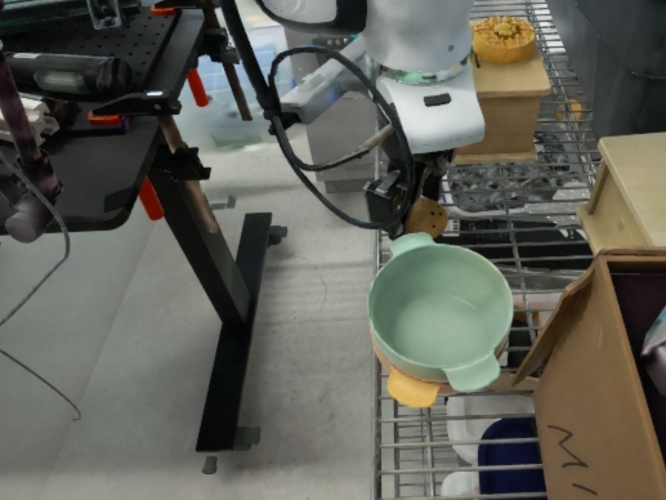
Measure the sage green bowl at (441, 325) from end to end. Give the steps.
Physical size ≈ 12.0 cm
Edge pixels: (369, 288), (508, 334)
Size in pixels = sqrt((508 - 369)^2 + (334 - 288)^2) = 146 px
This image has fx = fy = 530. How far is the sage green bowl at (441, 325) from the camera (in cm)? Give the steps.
Depth = focal length * physical size / size in pixels = 530 * 12.0 / 146 = 43.6 cm
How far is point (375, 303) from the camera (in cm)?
45.6
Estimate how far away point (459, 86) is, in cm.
41.5
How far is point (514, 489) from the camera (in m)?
0.728
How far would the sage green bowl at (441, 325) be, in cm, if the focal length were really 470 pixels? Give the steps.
Depth = focal length * physical size / size in pixels = 470 * 12.0 / 146 = 38.6 cm
